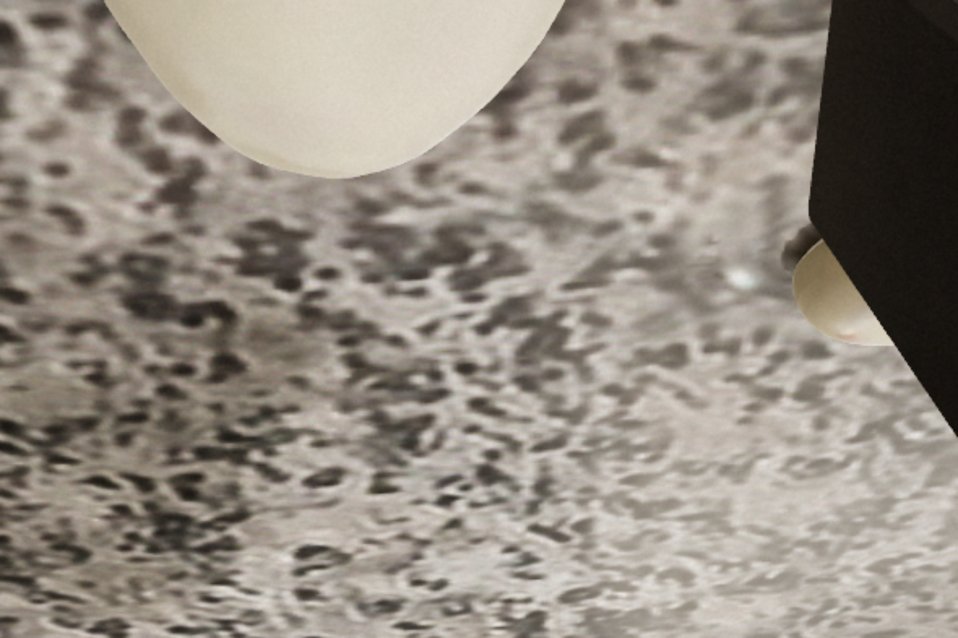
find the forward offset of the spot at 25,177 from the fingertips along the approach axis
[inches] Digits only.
2.0
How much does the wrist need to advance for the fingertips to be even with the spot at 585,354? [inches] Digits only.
2.8
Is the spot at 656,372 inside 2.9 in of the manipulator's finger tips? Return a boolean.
false
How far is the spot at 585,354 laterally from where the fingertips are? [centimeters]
right by 2.9
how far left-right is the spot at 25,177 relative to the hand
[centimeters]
left by 4.0
